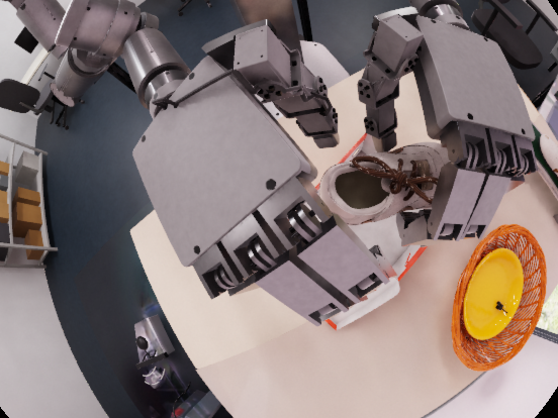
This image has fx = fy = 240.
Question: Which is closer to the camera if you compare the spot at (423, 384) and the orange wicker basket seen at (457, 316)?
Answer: The spot at (423, 384) and the orange wicker basket seen at (457, 316) differ in depth, and the closer of them is the orange wicker basket seen at (457, 316).

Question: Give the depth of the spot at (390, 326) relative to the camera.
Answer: Along the camera's viewing axis, the spot at (390, 326) is 39.8 cm out.

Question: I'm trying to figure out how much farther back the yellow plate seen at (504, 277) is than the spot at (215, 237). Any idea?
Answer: The additional distance from the camera to the yellow plate seen at (504, 277), beyond the spot at (215, 237), is 21.7 cm.

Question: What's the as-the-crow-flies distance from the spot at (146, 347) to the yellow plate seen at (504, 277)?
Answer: The vector from the spot at (146, 347) to the yellow plate seen at (504, 277) has a length of 169.0 cm.

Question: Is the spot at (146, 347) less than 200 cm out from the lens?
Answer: Yep

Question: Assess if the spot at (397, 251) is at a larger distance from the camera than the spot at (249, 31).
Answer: Yep

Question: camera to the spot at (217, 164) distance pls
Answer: In camera coordinates, the spot at (217, 164) has a depth of 12.1 cm.

